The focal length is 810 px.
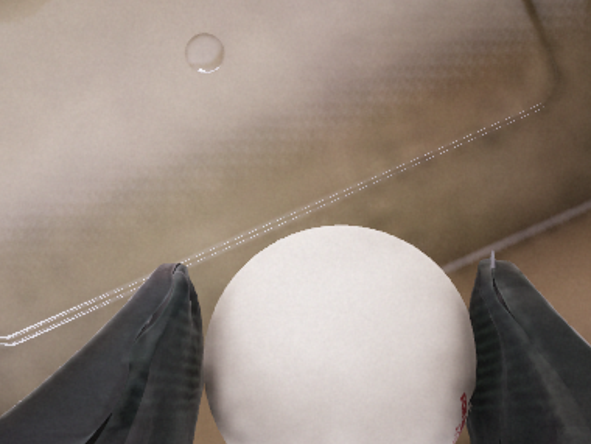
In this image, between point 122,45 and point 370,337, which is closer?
point 370,337

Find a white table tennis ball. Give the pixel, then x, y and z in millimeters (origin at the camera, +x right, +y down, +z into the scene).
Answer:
(332, 390), at (5, 21, 100)

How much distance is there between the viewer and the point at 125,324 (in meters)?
0.10

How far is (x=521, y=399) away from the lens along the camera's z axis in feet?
0.29

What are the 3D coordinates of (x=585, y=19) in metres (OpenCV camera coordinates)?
(0.080, -0.056, 0.221)

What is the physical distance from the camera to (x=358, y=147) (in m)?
0.22

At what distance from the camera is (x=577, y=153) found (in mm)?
221

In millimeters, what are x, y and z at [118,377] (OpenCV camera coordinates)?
(-18, 16, 85)

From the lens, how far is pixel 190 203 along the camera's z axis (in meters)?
0.22

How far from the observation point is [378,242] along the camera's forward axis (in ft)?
0.37

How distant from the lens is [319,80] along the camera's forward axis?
220 millimetres

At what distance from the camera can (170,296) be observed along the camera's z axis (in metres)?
0.11

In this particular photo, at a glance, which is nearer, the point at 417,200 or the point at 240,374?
the point at 240,374

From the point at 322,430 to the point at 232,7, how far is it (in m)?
0.15

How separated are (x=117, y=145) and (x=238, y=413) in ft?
0.43

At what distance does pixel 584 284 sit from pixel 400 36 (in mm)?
84

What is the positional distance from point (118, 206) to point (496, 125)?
0.343 ft
